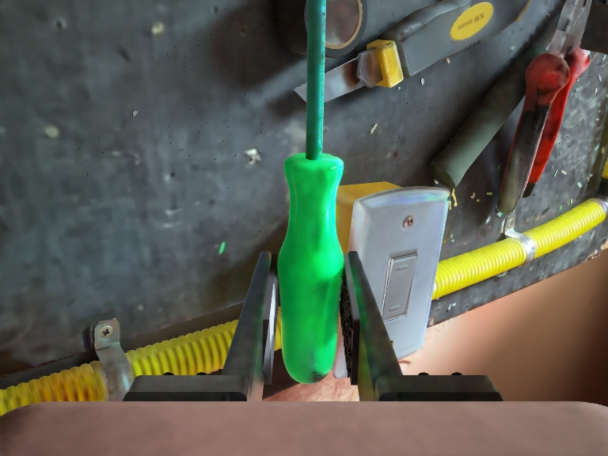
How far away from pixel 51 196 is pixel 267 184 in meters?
0.114

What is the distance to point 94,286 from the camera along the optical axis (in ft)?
0.859

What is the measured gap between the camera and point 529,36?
0.392 m

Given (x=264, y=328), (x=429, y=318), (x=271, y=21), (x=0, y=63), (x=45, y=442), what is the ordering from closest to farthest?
1. (x=45, y=442)
2. (x=264, y=328)
3. (x=0, y=63)
4. (x=271, y=21)
5. (x=429, y=318)

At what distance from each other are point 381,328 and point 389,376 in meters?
0.030

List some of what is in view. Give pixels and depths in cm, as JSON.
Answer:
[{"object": "green screwdriver", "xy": [311, 305], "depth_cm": 19.3}, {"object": "yellow conduit", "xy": [462, 273], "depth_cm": 39.6}, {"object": "red handled pliers", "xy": [548, 81], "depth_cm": 35.4}, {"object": "metal clamp", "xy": [507, 228], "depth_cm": 45.6}]

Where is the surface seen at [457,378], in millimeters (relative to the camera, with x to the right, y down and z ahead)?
(36, 35, 123)

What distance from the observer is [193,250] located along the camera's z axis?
0.287 meters

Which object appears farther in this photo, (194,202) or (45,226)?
(194,202)

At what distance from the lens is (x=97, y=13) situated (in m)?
0.224

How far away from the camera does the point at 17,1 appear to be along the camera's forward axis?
20.6 cm

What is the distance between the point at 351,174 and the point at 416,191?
0.162 feet

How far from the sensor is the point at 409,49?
0.301 meters

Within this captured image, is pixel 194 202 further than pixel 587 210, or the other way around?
pixel 587 210

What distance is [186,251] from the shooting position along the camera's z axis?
0.285 meters

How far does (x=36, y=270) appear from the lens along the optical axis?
243mm

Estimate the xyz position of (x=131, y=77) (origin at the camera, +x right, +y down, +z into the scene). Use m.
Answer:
(-0.079, -0.069, 0.240)

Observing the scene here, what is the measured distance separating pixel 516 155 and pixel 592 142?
15.7 cm
